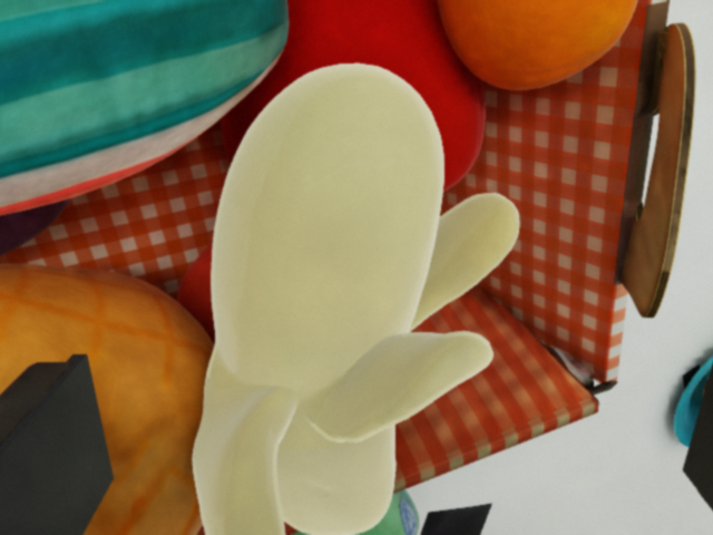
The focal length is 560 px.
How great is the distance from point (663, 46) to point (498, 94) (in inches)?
2.14

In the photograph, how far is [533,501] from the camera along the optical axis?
39.3 centimetres

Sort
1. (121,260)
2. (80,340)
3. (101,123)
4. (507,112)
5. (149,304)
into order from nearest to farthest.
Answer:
(101,123)
(80,340)
(149,304)
(507,112)
(121,260)

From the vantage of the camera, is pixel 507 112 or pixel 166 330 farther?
pixel 507 112

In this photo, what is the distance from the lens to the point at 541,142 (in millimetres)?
183

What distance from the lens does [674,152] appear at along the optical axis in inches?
5.02

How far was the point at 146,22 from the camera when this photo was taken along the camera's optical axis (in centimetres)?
9.3

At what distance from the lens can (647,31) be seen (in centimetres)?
14.4

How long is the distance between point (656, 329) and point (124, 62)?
14.30 inches

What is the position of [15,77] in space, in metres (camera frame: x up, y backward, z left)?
(0.027, -0.081, 0.049)

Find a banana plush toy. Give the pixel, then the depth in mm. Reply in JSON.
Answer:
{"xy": [382, 250], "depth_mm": 110}

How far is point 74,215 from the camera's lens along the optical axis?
0.198 m

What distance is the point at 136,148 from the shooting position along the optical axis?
3.99 inches

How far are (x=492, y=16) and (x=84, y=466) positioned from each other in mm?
118

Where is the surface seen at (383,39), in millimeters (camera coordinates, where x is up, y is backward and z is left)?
(57, -140, -7)

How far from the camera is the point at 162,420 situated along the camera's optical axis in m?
0.123

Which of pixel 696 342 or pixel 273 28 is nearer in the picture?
pixel 273 28

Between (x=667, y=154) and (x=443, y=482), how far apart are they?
0.883ft
